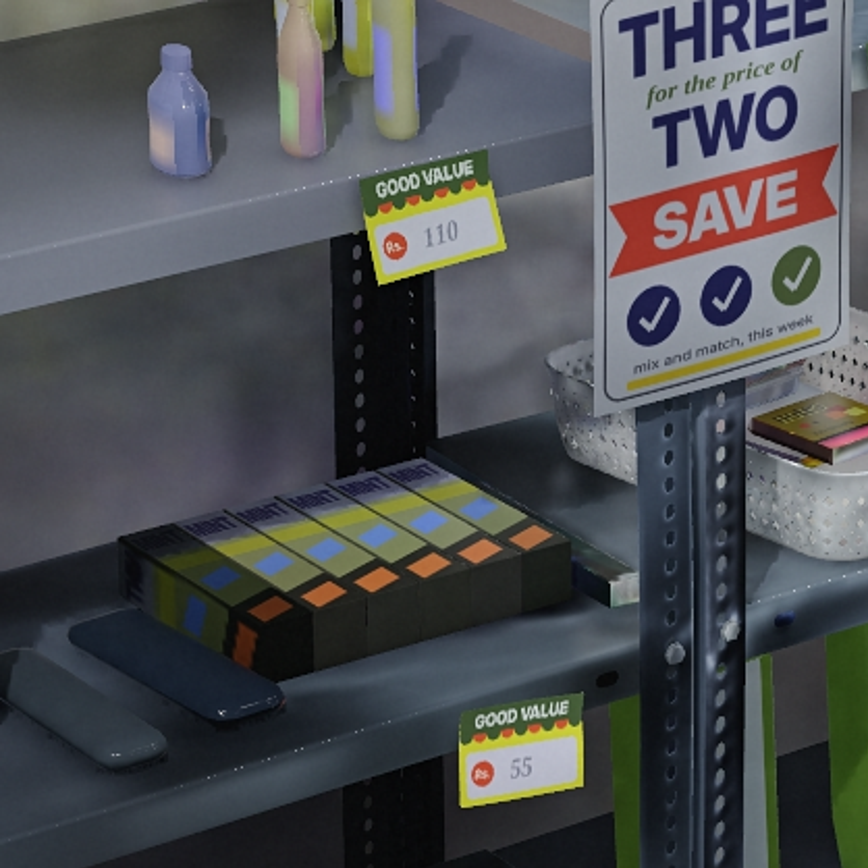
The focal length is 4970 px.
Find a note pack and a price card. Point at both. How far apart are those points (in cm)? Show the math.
Note pack: pixel (798, 424), depth ≈ 368.7 cm
Price card: pixel (501, 746), depth ≈ 330.8 cm
Offset across the image ≈ 29.3 cm
Depth offset = 368.7 - 330.8 = 37.9 cm
Straight-line distance = sqrt(offset across the image^2 + depth offset^2) = sqrt(29.3^2 + 37.9^2) = 47.9 cm
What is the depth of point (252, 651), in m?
3.29
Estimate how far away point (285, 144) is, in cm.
313.5
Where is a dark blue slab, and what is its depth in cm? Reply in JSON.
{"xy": [241, 690], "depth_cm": 324.3}
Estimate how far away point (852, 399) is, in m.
3.74
